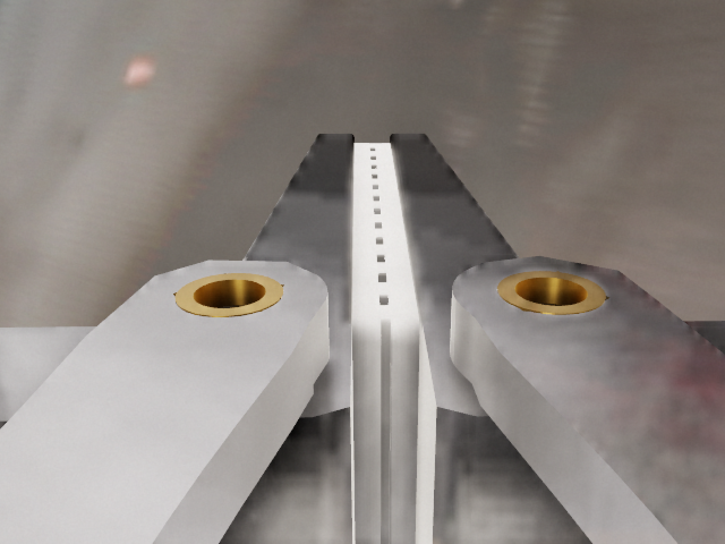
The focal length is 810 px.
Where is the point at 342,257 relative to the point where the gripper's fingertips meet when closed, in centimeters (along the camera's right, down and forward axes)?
(-0.3, 0.5, -4.3)

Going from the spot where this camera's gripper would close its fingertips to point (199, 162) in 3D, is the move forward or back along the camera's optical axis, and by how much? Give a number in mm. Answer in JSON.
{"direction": "forward", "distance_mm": 89}

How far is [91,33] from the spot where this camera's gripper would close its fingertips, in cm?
15.5

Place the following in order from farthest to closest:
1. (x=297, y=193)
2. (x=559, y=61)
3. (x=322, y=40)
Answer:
(x=322, y=40) > (x=559, y=61) > (x=297, y=193)

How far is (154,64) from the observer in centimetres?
21.1

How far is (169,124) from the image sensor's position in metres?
0.204

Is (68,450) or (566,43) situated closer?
(68,450)

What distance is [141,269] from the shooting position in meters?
0.198

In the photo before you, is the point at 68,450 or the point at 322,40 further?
the point at 322,40

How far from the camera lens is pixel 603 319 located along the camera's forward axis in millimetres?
42

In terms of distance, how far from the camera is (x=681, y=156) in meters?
0.140

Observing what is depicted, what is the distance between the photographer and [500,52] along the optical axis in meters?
0.162

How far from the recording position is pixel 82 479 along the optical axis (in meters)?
0.030

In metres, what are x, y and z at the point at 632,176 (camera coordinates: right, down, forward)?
(0.048, -0.017, 0.144)

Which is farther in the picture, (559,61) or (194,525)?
(559,61)

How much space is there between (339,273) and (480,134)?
0.107 m

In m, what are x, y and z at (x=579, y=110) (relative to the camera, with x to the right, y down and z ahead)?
(0.041, -0.030, 0.152)

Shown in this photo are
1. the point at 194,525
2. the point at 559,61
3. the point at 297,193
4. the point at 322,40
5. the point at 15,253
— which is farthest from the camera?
the point at 15,253

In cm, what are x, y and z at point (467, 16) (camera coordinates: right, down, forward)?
(2.2, -5.3, 16.8)

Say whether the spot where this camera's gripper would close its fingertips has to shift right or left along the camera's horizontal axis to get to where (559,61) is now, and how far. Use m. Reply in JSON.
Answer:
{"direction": "right", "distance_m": 0.037}

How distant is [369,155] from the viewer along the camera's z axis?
0.097m

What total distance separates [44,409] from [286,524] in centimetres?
1.6

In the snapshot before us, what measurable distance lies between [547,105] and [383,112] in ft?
0.118

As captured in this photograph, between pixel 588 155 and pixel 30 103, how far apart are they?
0.535ft

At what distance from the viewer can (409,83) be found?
6.75 inches

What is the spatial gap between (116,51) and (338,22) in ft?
0.232

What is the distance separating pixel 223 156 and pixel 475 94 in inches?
2.50
